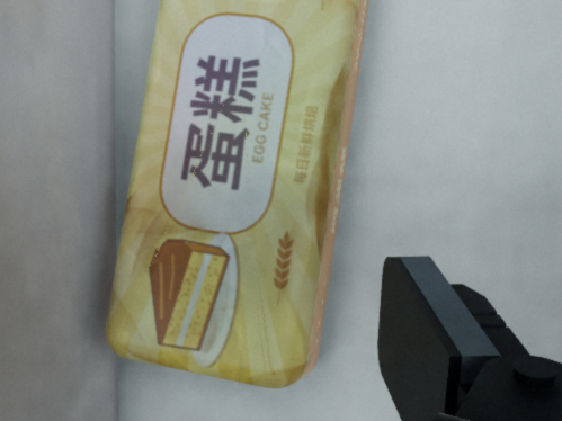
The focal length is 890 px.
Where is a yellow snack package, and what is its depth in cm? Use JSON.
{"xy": [266, 207], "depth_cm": 25.3}
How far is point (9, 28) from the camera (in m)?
0.229
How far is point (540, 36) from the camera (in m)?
0.269
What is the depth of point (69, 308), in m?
0.261
